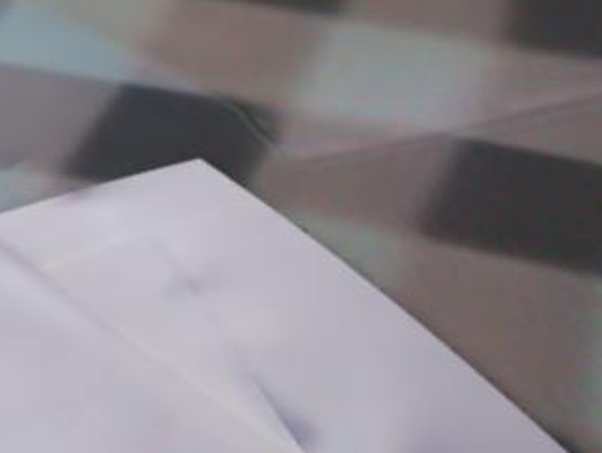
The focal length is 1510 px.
Find the distance between the white paper at <384, 382> and the spot at <326, 130>.
Options: 0.213 m | 0.127 m
0.213 m
When you look at this picture and think about how far things are from the camera, which would you say is nearer, the white paper at <384, 382> or the spot at <165, 25>?
Options: the spot at <165, 25> | the white paper at <384, 382>
the white paper at <384, 382>
i need the depth for the spot at <503, 375>
Options: 0.694 m | 0.989 m
0.694 m
Find the depth of the spot at <587, 66>.
Options: 0.459 m | 0.915 m | 1.826 m
0.915 m
Distance from camera to the spot at <354, 154>: does it exceed 0.4 m?
Options: Yes | No
Yes
how far away is the spot at <326, 130> from the camera in this shot
Options: 0.440 m | 0.858 m
0.858 m
